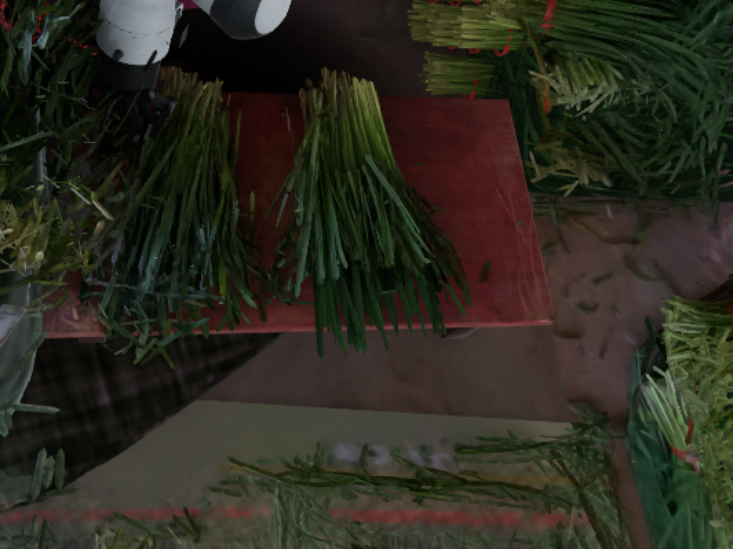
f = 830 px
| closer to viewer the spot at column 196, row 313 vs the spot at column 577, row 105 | the spot at column 196, row 313 |
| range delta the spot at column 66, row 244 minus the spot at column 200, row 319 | -0.165 m |
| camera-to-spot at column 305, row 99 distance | 1.156 m |
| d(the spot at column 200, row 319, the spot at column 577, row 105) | 0.726 m |
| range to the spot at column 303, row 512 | 1.255 m |
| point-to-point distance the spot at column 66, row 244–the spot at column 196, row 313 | 0.214 m |
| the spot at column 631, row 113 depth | 1.401 m |
